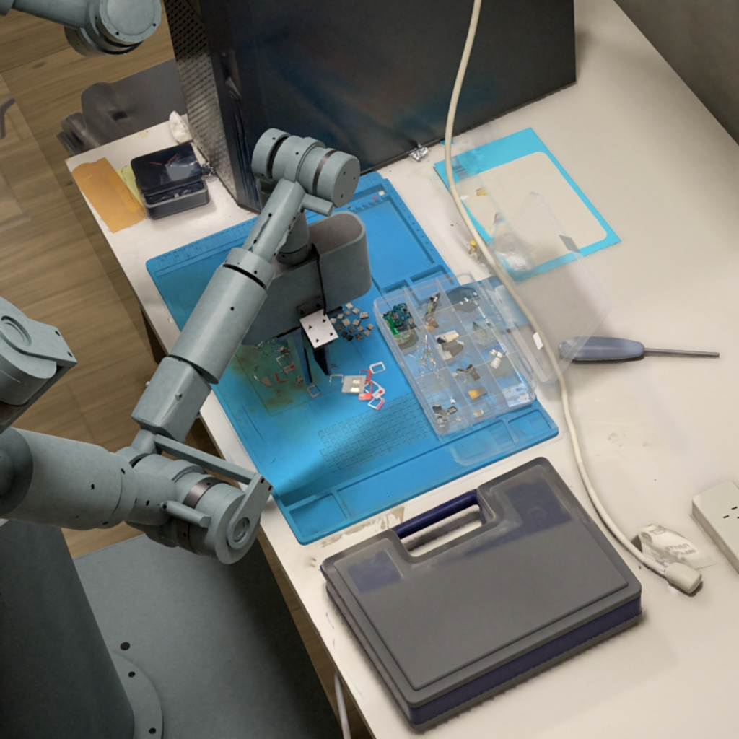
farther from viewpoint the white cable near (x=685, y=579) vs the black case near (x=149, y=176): the black case
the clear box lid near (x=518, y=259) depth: 2.38 metres
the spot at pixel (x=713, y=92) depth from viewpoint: 2.62 metres
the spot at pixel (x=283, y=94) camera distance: 2.44 metres
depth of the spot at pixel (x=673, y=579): 2.16 metres
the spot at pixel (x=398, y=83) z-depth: 2.51 metres
